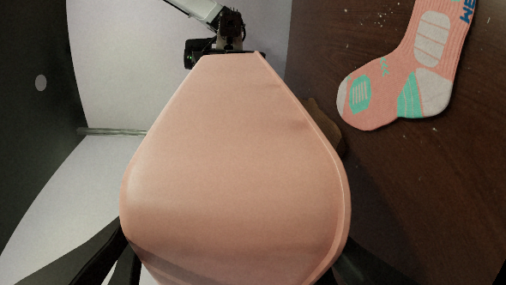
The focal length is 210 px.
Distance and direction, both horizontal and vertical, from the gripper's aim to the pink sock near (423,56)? 20.2 cm to the right, then 7.8 cm up
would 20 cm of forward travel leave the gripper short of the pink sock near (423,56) No
